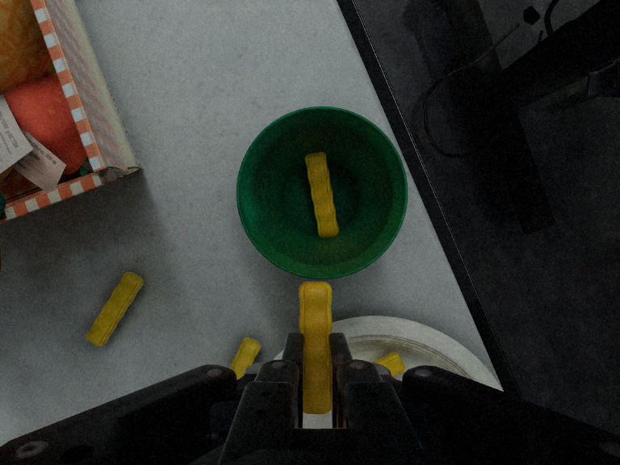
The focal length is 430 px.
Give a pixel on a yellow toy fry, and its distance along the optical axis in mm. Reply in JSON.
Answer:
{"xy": [102, 326], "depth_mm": 275}

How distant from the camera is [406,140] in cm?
33.6

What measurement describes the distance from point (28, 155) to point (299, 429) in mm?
186

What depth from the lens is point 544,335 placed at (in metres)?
1.154

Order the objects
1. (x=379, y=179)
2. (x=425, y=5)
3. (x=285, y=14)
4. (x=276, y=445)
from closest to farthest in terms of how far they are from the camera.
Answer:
(x=276, y=445), (x=379, y=179), (x=285, y=14), (x=425, y=5)

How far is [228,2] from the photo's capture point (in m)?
0.272

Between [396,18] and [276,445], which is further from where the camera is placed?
[396,18]

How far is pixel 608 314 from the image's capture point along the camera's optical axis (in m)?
1.147

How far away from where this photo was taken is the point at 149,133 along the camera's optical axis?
27.8cm

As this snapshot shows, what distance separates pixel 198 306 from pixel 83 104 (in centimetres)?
14.9

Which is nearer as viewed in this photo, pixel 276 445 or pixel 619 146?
pixel 276 445

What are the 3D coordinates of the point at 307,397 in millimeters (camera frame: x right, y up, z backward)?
(-1, -65, -168)

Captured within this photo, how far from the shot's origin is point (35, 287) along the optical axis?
0.937 ft

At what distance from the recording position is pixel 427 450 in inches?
3.47

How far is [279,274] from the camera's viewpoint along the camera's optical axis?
0.282 metres

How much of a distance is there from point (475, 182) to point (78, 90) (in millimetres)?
1100

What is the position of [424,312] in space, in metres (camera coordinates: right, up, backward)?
(0.075, -0.052, -0.281)

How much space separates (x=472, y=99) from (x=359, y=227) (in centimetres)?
102.1
